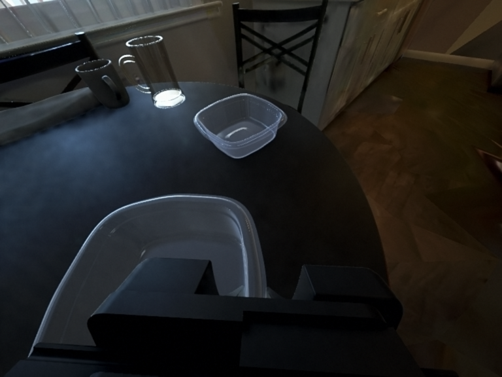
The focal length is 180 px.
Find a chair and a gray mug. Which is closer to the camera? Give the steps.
Chair: at (272, 17), depth ≈ 91.8 cm
Gray mug: at (103, 71), depth ≈ 47.4 cm
Compare the depths: 47.4 < 91.8
Answer: gray mug
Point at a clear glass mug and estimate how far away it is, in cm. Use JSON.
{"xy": [154, 76], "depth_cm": 47.3}
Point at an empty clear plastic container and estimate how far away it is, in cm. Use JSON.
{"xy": [233, 125], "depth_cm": 45.5}
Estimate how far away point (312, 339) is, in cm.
3.2
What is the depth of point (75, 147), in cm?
44.1
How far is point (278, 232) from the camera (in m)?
0.271
